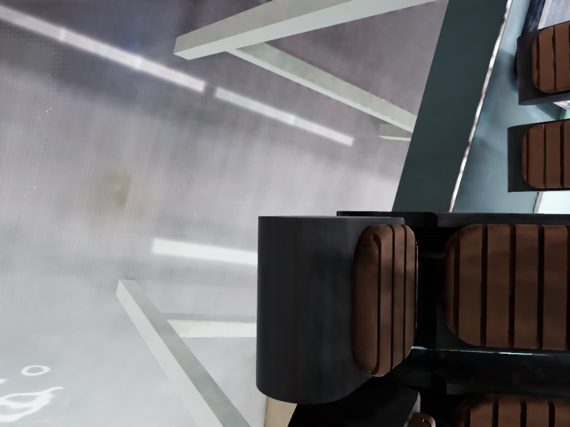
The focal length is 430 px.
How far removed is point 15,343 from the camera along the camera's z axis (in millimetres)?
733

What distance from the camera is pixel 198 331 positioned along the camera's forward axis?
709 millimetres

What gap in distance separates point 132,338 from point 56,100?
458mm

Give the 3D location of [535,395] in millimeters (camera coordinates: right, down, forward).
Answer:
(36, 26, 62)

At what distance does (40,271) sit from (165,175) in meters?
0.266

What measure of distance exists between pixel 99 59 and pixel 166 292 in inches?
17.50

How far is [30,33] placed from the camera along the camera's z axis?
65.6 centimetres

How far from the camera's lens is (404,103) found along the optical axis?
1115 millimetres

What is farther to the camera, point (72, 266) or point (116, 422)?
point (116, 422)

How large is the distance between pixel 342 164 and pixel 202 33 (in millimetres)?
484

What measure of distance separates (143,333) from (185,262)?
23.1cm

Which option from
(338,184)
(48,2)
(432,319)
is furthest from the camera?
(338,184)

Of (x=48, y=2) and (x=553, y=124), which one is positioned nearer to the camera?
(x=553, y=124)

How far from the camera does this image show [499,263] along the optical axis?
0.061 metres

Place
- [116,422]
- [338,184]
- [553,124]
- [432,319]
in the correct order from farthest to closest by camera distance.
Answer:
[338,184], [116,422], [553,124], [432,319]

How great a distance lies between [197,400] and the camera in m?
0.487

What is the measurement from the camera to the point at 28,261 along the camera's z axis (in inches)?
28.28

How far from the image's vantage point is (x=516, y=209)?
0.530 ft

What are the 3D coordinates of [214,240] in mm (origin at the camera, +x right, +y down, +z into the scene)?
(-147, 56, 897)

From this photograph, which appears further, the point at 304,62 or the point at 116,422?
the point at 116,422

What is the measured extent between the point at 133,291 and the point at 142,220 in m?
0.132

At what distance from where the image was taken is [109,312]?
31.88 inches

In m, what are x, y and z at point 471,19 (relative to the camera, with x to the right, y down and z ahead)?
(0.063, -0.066, 0.146)
